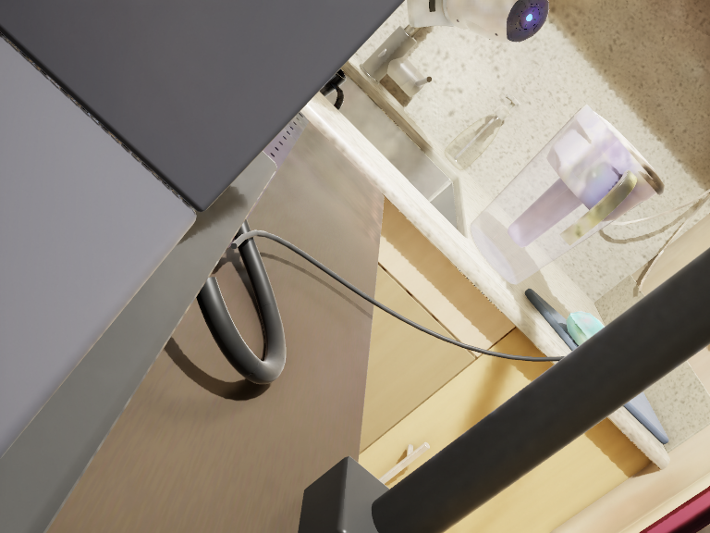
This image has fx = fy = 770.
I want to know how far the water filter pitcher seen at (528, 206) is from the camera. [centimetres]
113 cm.
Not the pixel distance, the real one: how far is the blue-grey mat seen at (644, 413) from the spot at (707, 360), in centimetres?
17 cm.
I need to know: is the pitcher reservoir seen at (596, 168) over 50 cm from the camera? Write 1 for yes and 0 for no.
1
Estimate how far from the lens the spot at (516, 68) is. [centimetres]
157 cm.
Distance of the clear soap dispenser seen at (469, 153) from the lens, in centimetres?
156 cm.
